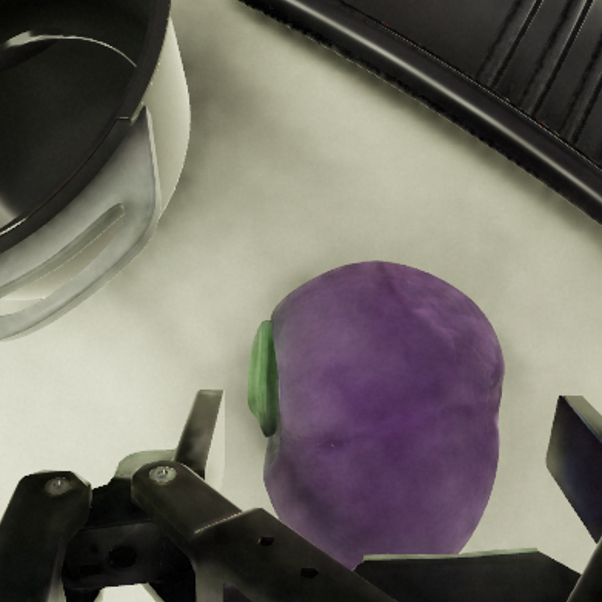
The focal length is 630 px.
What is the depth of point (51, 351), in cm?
20.2
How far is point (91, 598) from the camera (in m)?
0.105
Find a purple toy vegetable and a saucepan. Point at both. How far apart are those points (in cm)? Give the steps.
Purple toy vegetable: pixel (364, 379), depth ≈ 14.1 cm
Saucepan: pixel (37, 77), depth ≈ 20.7 cm
Gap across the image ≈ 14.0 cm
Depth gap = 20.7 - 14.1 = 6.6 cm
Straight-line distance = √(gap across the image² + depth gap²) = √(14.0² + 6.6²) = 15.5 cm
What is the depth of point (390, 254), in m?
0.199
